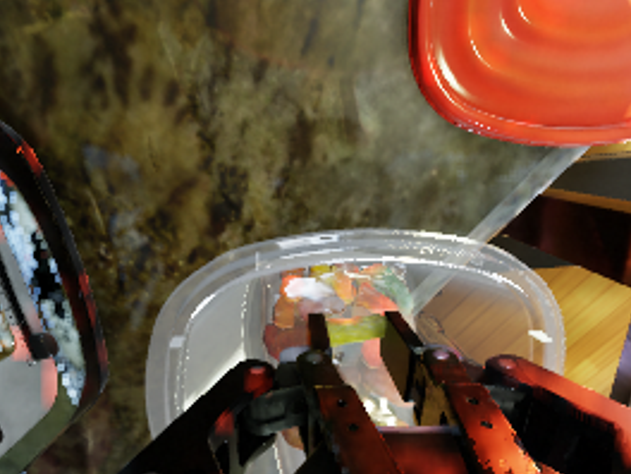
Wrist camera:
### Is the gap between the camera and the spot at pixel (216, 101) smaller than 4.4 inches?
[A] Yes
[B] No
B

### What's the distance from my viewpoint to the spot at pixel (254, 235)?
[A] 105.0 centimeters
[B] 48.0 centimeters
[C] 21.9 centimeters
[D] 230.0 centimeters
C

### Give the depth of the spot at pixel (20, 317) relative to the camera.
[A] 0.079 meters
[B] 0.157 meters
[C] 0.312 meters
B

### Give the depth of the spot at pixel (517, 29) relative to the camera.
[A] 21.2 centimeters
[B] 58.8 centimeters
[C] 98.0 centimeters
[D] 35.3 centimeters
A

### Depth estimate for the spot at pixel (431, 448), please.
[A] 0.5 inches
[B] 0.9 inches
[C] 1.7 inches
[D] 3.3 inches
D

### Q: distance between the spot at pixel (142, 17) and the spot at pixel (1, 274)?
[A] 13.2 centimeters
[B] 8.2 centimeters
A

